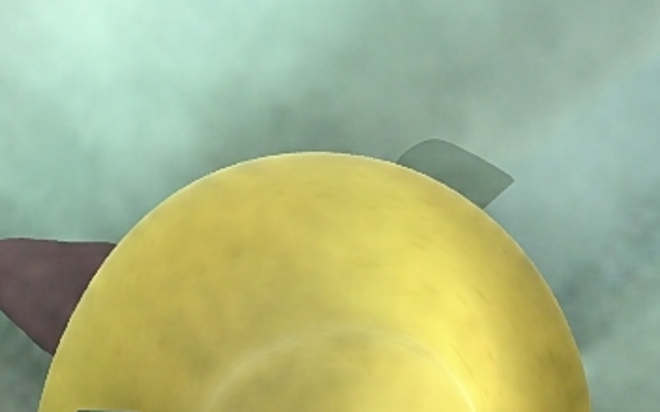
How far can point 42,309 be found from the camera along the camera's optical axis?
0.779 feet

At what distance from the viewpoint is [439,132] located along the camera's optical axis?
0.233 meters

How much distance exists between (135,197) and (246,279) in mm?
82

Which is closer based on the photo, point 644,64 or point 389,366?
point 389,366

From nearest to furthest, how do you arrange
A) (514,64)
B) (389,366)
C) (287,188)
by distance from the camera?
1. (389,366)
2. (287,188)
3. (514,64)

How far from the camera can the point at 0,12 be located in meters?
0.228

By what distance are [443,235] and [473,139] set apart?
6.8 centimetres

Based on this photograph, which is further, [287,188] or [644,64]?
[644,64]

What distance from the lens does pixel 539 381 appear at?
16.5 cm

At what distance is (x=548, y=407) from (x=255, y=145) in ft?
0.280

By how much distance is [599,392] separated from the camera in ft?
0.713

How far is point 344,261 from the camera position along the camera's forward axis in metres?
0.156

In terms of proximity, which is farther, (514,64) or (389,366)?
(514,64)

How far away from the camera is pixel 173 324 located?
0.522 ft

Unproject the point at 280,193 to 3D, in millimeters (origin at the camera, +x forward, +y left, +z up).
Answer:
(169, 6, 1)

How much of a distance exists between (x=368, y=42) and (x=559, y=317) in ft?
0.230

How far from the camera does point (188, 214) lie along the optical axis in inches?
6.82

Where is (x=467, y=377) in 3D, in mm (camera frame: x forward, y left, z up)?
(151, -15, -19)

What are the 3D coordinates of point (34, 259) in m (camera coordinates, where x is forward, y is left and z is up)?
(0.236, 0.050, -0.009)

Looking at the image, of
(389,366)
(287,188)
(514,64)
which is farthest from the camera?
(514,64)

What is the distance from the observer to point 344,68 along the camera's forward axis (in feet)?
0.755

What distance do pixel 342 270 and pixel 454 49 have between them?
8.4cm

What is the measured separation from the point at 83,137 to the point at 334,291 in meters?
0.093
